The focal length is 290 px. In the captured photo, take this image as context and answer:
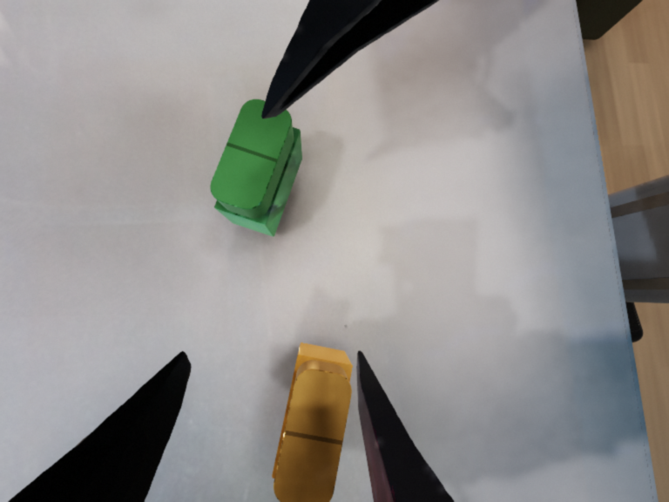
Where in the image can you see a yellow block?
(305, 478)

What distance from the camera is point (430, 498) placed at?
67 mm

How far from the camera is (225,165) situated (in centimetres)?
15.0

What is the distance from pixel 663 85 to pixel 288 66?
1783 millimetres

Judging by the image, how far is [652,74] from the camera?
115.5cm

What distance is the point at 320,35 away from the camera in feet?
0.273

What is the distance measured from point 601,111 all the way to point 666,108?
10.94 inches

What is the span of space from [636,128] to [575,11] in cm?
130.9

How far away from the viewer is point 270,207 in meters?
0.168

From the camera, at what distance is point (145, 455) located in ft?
0.299

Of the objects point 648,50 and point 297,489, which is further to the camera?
point 648,50

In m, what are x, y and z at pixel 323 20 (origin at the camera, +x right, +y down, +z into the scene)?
(-0.003, -0.063, 0.080)

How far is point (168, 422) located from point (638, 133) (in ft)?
5.449

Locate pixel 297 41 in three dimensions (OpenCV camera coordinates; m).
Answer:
(-0.011, -0.063, 0.087)

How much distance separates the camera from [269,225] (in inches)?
6.99

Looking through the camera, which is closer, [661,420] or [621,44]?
[661,420]

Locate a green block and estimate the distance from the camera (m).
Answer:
(254, 155), 0.152 m

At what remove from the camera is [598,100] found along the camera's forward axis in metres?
1.121

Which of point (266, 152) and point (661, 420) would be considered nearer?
point (266, 152)
